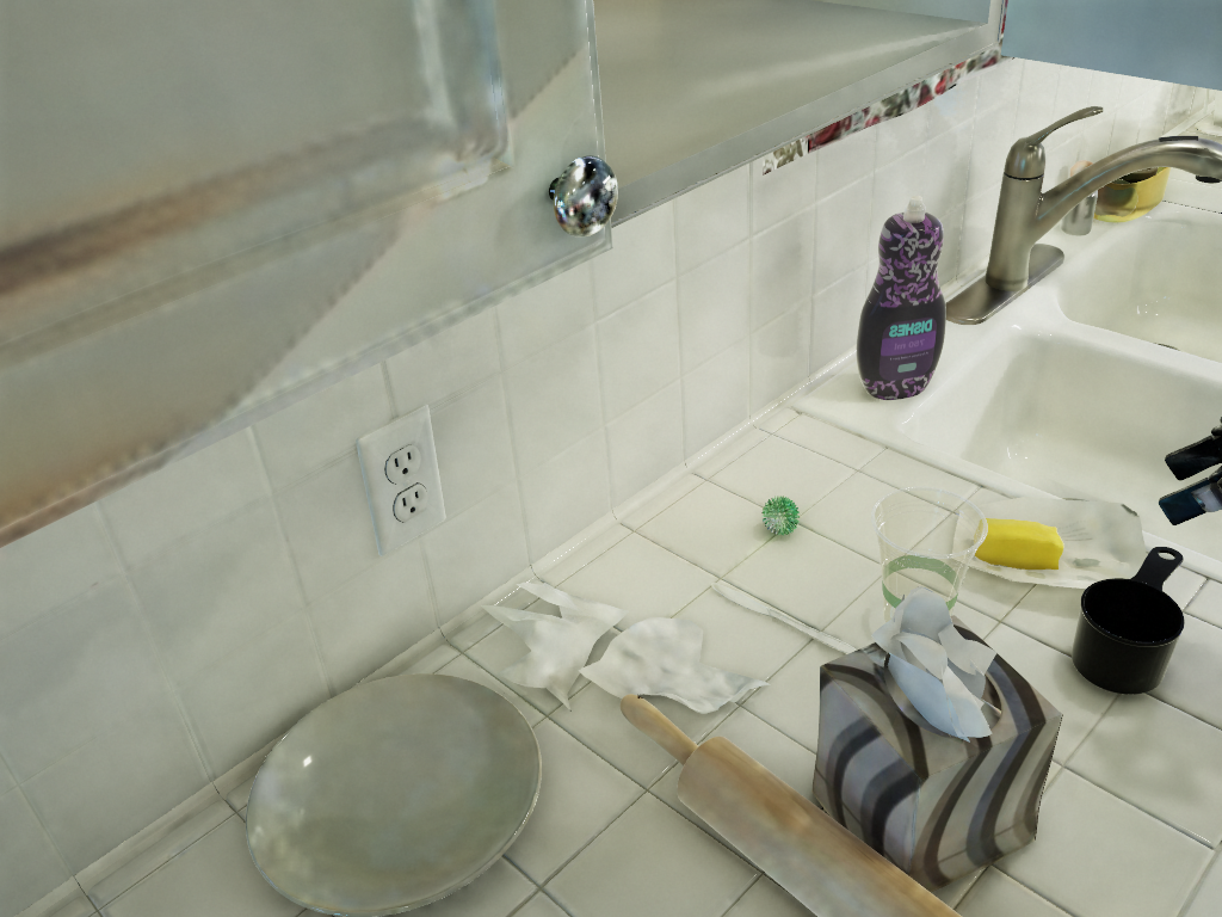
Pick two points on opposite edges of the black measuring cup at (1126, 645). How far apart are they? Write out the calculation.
Actual span ≈ 11.0 cm
Edge pixels: (1118, 693), (1141, 566)
Apparent span = sqrt((1141 - 1118)^2 + (693 - 566)^2) = 129 px
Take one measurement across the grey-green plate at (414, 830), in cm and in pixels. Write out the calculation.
Actual span ≈ 21.9 cm
Edge pixels: (255, 863), (531, 725)
Apparent span = sqrt((531 - 255)^2 + (863 - 725)^2) = 309 px
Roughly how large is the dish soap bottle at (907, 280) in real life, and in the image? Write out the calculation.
Actual span ≈ 23.5 cm
Edge pixels: (893, 399), (918, 196)
Apparent span = sqrt((918 - 893)^2 + (399 - 196)^2) = 205 px
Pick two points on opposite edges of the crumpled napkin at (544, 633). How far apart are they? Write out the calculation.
Actual span ≈ 10.1 cm
Edge pixels: (486, 605), (588, 655)
Apparent span = sqrt((588 - 486)^2 + (655 - 605)^2) = 114 px
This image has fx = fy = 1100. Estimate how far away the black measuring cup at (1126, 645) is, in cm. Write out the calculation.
Depth = focal length * actual span / apparent span = 1100 * 11.0 / 129 = 93.8 cm
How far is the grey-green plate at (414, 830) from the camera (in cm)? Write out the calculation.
Depth = focal length * actual span / apparent span = 1100 * 21.9 / 309 = 78.0 cm
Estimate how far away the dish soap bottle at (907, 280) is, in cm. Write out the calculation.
Depth = focal length * actual span / apparent span = 1100 * 23.5 / 205 = 126.1 cm
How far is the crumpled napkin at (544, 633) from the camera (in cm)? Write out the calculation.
Depth = focal length * actual span / apparent span = 1100 * 10.1 / 114 = 97.5 cm
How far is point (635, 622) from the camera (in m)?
0.991
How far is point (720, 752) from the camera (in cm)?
79.2
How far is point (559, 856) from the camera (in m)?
0.797
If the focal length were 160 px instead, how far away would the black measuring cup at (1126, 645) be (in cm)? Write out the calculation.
Depth = focal length * actual span / apparent span = 160 * 11.0 / 129 = 13.6 cm
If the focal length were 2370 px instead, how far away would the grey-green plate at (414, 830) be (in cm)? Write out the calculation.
Depth = focal length * actual span / apparent span = 2370 * 21.9 / 309 = 168.0 cm
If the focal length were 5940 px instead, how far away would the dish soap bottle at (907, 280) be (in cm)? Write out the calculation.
Depth = focal length * actual span / apparent span = 5940 * 23.5 / 205 = 680.9 cm
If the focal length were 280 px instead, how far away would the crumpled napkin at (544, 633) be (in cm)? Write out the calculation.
Depth = focal length * actual span / apparent span = 280 * 10.1 / 114 = 24.8 cm
